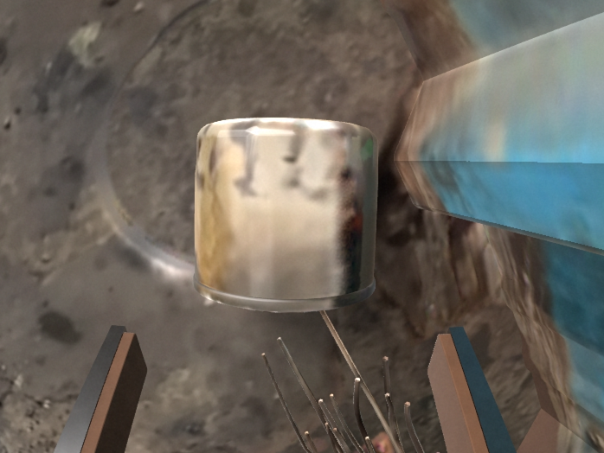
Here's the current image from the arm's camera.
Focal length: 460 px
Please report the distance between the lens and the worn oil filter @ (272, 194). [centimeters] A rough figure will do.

13cm from the camera.

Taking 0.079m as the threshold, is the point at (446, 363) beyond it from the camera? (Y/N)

Y

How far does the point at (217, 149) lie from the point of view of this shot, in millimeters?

I'd estimate 140mm.

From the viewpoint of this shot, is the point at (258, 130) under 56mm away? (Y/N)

N

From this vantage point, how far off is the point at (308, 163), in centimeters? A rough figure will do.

The depth is 13cm.

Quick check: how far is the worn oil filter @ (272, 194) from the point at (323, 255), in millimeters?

I get 24mm.

